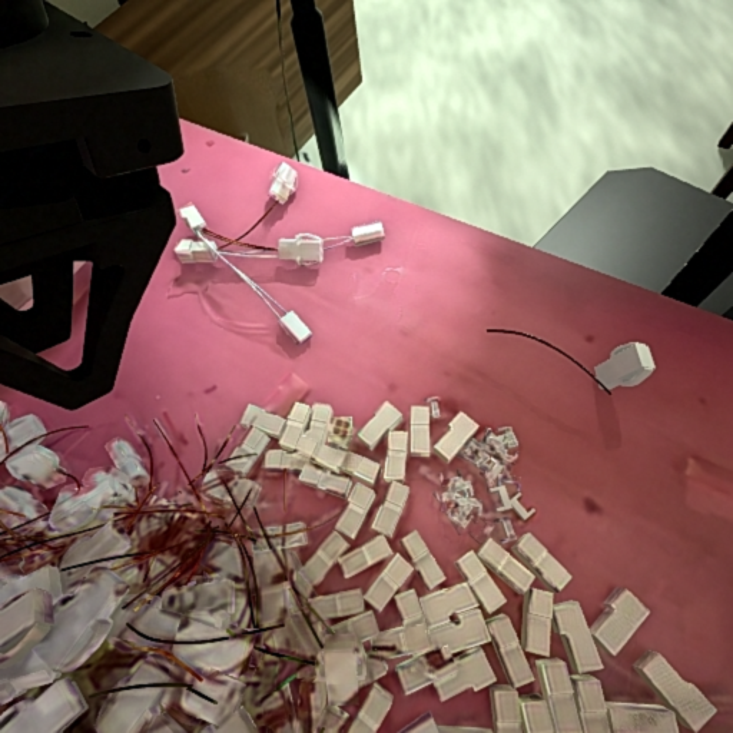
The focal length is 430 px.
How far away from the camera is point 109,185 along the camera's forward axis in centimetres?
9.6

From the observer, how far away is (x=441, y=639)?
18.5cm

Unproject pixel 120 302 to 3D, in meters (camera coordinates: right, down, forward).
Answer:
(-0.069, -0.018, 0.121)

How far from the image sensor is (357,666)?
0.179 meters

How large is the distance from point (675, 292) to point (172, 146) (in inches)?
30.54

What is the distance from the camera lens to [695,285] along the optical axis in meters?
0.632

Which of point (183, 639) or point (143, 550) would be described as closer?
point (183, 639)

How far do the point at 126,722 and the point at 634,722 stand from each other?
189 mm

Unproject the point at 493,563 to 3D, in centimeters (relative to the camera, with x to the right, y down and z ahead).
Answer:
(5.6, 8.8, 19.3)

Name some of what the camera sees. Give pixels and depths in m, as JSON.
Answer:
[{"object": "whitish angular block", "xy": [80, 622], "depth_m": 0.148}, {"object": "off-white notched block", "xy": [610, 626], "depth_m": 0.180}]

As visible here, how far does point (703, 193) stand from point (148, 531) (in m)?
1.087

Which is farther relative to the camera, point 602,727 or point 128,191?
point 602,727

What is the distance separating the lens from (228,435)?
0.237m

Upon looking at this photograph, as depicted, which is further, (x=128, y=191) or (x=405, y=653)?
(x=405, y=653)

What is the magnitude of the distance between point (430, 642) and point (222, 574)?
0.095 metres

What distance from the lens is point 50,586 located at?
163 mm

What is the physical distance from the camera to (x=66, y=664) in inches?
5.67

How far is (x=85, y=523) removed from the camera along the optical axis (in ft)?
0.698
